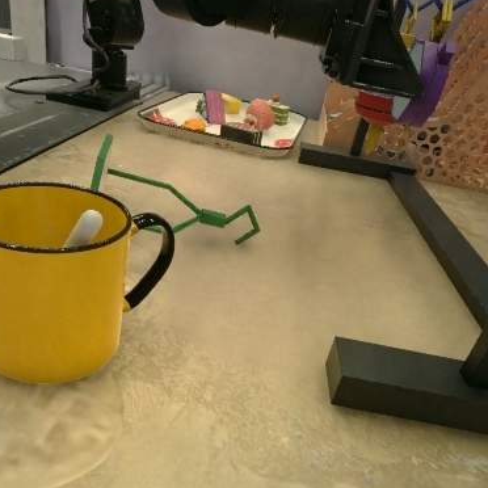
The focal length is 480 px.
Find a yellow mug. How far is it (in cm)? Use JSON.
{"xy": [19, 227], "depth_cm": 29.4}
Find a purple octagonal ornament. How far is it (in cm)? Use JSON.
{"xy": [429, 59], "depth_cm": 46.5}
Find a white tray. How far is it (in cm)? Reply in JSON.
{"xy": [175, 108], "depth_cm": 93.6}
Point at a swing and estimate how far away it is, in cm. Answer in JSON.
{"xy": [104, 156], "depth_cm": 37.7}
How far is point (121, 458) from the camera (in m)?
0.237
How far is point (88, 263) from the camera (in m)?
0.236
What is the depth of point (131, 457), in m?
0.239
